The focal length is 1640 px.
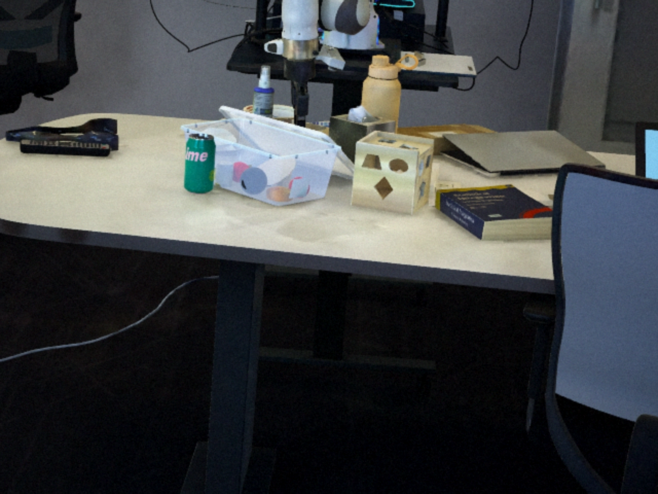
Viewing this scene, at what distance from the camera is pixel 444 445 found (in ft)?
13.897

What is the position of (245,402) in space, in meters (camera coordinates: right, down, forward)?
(-0.189, 0.352, 3.705)

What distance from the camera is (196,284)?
5349mm

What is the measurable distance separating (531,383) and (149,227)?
2.696 ft

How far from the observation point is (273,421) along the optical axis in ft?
14.093

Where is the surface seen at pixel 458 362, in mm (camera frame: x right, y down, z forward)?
(380, 341, 4837)

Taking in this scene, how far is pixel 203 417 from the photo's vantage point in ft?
14.054

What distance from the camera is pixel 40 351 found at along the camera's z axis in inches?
183.04

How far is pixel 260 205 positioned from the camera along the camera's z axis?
3.480 metres

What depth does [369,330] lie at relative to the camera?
504.7 centimetres

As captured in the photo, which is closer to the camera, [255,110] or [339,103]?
[255,110]

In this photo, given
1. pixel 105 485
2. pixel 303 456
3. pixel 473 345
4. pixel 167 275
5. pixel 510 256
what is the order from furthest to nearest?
pixel 167 275 > pixel 473 345 > pixel 303 456 > pixel 105 485 > pixel 510 256

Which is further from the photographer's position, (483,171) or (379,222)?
(483,171)

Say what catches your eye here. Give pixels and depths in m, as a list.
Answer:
- wooden shape sorter cube (378,176): 3.498 m
- translucent plastic container (240,113): 3.729 m
- spray bottle (261,95): 3.976 m
- blue book (519,216): 3.385 m
- silver laptop (550,146): 4.082 m

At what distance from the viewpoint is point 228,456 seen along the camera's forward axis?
374.3cm

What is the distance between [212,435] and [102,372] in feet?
2.905

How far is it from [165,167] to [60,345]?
45.44 inches

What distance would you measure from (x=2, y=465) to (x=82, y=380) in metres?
0.595
